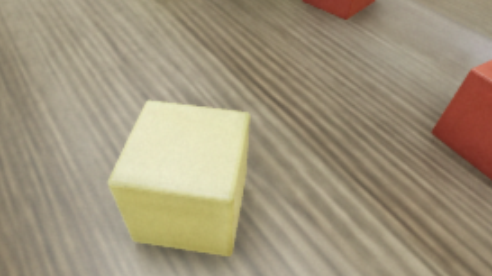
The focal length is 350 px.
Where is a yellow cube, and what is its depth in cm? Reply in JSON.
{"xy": [204, 174], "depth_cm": 7.8}
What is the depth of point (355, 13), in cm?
18.2
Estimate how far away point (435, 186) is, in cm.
11.3
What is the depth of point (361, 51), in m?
0.16
